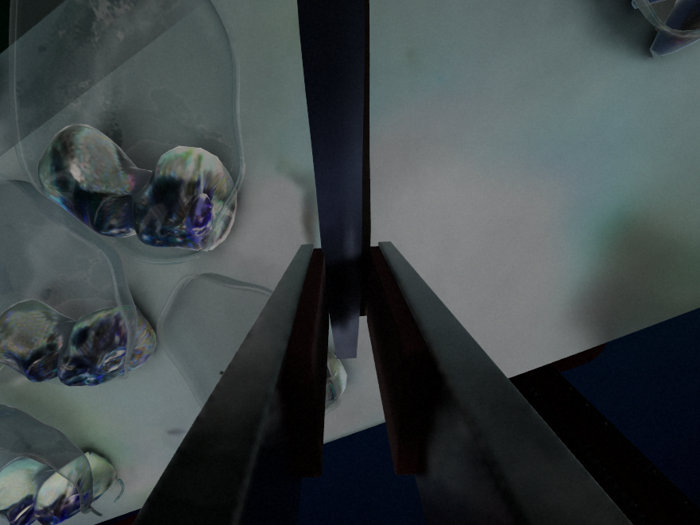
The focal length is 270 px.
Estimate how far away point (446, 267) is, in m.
0.197
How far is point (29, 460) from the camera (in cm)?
26.7
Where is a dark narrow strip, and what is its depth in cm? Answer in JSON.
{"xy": [326, 10], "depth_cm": 4.9}
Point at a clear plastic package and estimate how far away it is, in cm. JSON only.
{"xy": [102, 136], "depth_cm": 14.3}
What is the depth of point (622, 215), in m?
0.183
